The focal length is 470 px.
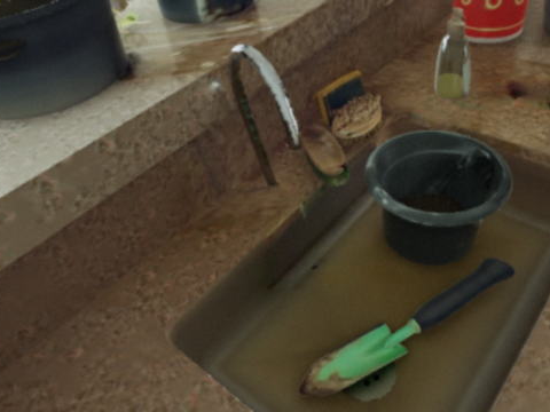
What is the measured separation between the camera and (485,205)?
0.63 meters

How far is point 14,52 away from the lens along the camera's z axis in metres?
0.50

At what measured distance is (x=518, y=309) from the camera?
65.5cm

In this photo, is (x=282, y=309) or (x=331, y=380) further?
(x=282, y=309)

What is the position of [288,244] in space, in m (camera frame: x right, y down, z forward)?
(0.021, 0.061, 0.748)

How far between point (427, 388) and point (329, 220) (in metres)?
0.32

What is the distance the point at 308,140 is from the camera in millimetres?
754

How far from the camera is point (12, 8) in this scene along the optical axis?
1.762 feet

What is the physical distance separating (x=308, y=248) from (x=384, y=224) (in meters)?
0.13

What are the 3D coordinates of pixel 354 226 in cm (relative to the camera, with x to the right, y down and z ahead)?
(13.8, 3.5, 81.4)

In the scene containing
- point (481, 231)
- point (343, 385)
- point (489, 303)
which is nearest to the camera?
point (343, 385)

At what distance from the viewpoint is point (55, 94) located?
1.799 ft

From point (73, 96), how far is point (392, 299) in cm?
50.7

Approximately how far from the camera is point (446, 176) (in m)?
0.79

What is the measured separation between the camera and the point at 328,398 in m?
0.60

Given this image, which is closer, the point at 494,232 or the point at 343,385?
the point at 343,385

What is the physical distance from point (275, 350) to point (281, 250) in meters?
0.15
